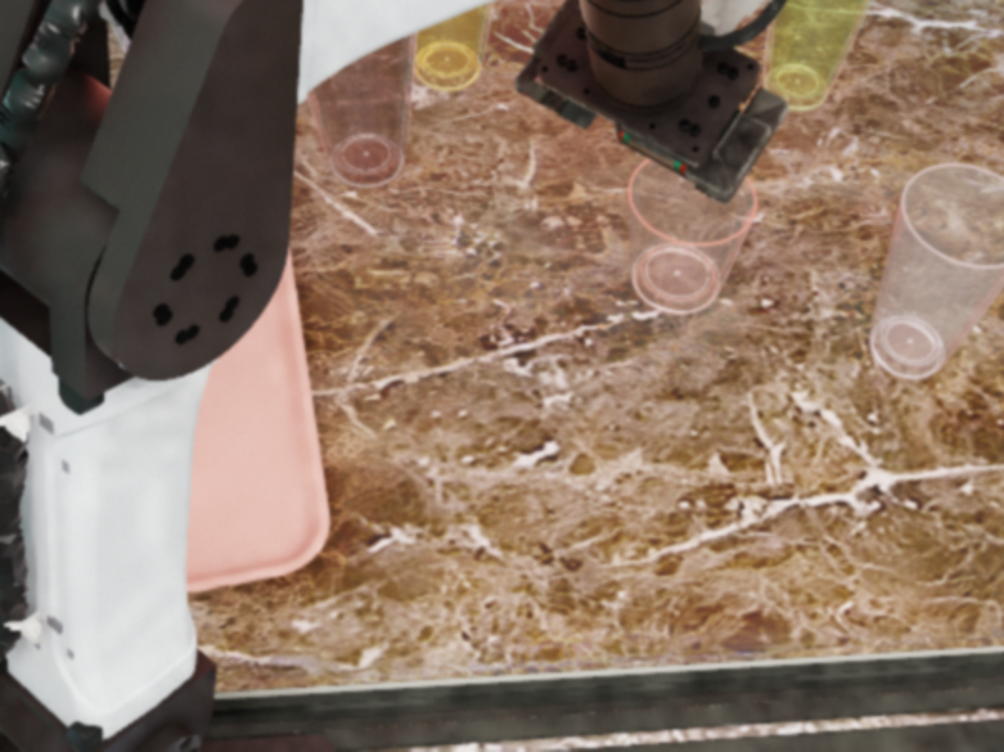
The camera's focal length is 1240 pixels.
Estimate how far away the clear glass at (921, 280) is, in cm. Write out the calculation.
True size ≈ 14.5 cm
Endpoints: (869, 350), (999, 176)
Size in the image = √((999 − 869)² + (350 − 176)²) = 217 px
Depth = focal length × true size / size in the image = 1240 × 14.5 / 217 = 82.9 cm
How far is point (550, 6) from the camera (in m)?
1.03
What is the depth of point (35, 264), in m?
0.34
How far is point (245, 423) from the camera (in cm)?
76.0
